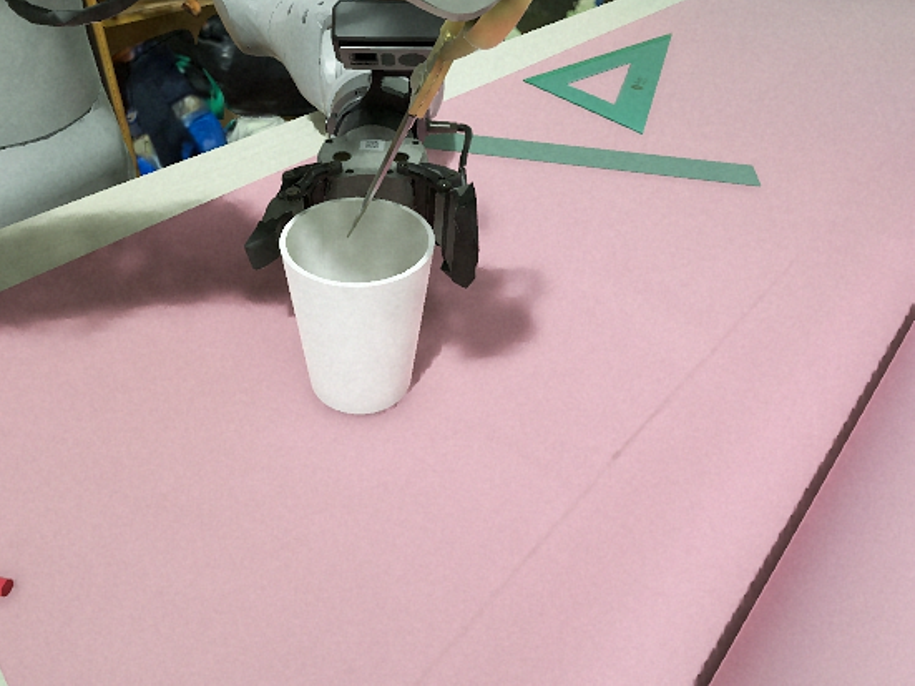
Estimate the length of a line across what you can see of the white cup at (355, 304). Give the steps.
Real size ~ 7.3 cm
Endpoints: (290, 293), (421, 316)
Size in the image = sqrt((421 - 290)**2 + (316 - 293)**2) = 133 px
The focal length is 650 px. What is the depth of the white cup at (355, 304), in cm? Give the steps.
Depth = focal length * real size / size in the image = 650 * 7.3 / 133 = 35.7 cm
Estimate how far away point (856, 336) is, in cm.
45.0
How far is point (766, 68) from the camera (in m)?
0.839
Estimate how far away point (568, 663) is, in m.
0.287
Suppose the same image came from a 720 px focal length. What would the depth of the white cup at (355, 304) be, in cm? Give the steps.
Depth = focal length * real size / size in the image = 720 * 7.3 / 133 = 39.5 cm
